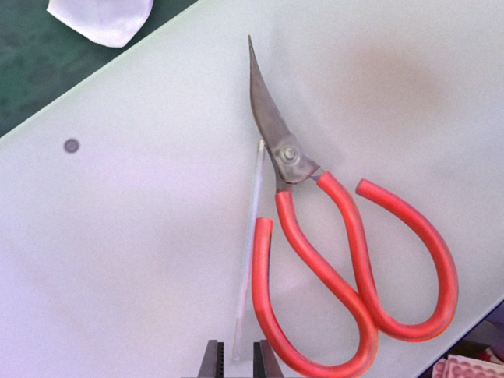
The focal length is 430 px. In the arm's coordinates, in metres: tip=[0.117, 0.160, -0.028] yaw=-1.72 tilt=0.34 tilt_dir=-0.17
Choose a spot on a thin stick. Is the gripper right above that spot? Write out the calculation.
Thin stick: at (254, 213)
Where the gripper would land: (237, 359)
Gap right in the image ≈ 0.009 m
Gap up in the image ≈ 0.077 m
Image right, in the arm's axes = (cos(yaw), sin(yaw)) = (cos(-1.72), sin(-1.72)) = (-0.149, -0.989)
Image up, in the arm's axes = (-sin(yaw), cos(yaw)) = (0.989, -0.149)
Move = gap right × image right + gap up × image up = 0.009 × (-0.149, -0.989) + 0.077 × (0.989, -0.149) = (0.075, -0.020) m
New position = tip + move = (0.117, 0.160) + (0.075, -0.020) = (0.192, 0.140) m
Distance to move = √(0.075² + (-0.020)²) = 0.078 m
Lined up (within 0.02 m)? 0.078 ≥ 0.02, so no
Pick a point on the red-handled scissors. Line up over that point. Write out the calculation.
Red-handled scissors: at (299, 171)
Where the gripper would land: (237, 359)
Gap right in the image ≈ 0.033 m
Gap up in the image ≈ 0.099 m
Image right, in the arm's axes = (cos(yaw), sin(yaw)) = (cos(-1.72), sin(-1.72)) = (-0.149, -0.989)
Image up, in the arm's axes = (-sin(yaw), cos(yaw)) = (0.989, -0.149)
Move = gap right × image right + gap up × image up = 0.033 × (-0.149, -0.989) + 0.099 × (0.989, -0.149) = (0.093, -0.047) m
New position = tip + move = (0.117, 0.160) + (0.093, -0.047) = (0.210, 0.113) m
Distance to move = √(0.093² + (-0.047)²) = 0.104 m
Lined up before the move (within 0.02 m)? 0.104 ≥ 0.02, so no
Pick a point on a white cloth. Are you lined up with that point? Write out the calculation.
White cloth: at (114, 6)
Where the gripper would land: (237, 359)
Gap right in the image ≈ -0.086 m
Gap up in the image ≈ 0.238 m
Image right, in the arm's axes = (cos(yaw), sin(yaw)) = (cos(-1.72), sin(-1.72)) = (-0.149, -0.989)
Image up, in the arm's axes = (-sin(yaw), cos(yaw)) = (0.989, -0.149)
Move = gap right × image right + gap up × image up = -0.086 × (-0.149, -0.989) + 0.238 × (0.989, -0.149) = (0.248, 0.050) m
New position = tip + move = (0.117, 0.160) + (0.248, 0.050) = (0.365, 0.210) m
Distance to move = √(0.248² + 0.050²) = 0.253 m
Lined up (within 0.02 m)? 0.253 ≥ 0.02, so no
